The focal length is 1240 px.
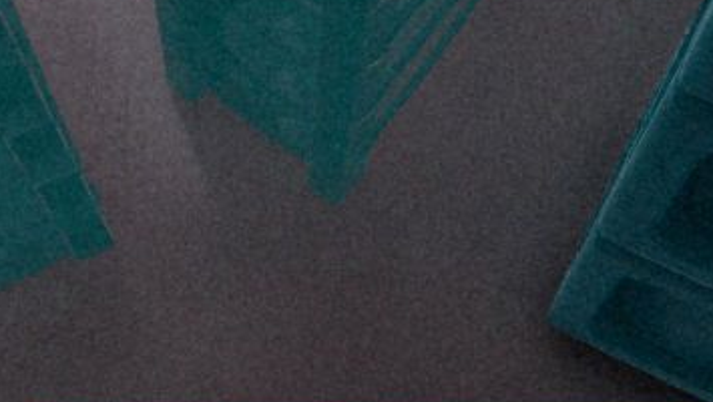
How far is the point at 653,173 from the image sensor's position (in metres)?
0.150

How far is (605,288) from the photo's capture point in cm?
18.9

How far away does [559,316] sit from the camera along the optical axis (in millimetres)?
209

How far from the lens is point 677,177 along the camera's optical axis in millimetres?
149

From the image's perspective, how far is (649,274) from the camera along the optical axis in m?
0.176

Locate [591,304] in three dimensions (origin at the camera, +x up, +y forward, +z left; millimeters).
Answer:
(-16, 197, -37)

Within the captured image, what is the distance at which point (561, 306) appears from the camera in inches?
8.06

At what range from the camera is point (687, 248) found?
6.59 inches

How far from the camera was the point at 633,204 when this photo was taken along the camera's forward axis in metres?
0.160

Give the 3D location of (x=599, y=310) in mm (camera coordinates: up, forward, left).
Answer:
(-18, 206, -40)

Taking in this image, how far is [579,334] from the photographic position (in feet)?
0.694
